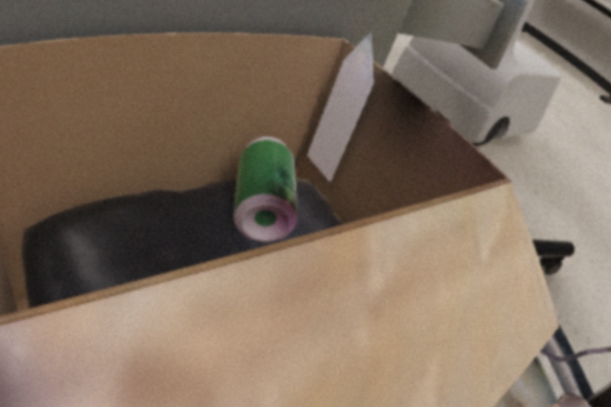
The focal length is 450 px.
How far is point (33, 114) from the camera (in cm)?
37.7
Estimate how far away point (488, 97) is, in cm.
110.0
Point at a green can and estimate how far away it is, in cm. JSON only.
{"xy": [270, 158], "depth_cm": 47.8}
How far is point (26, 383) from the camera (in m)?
0.160
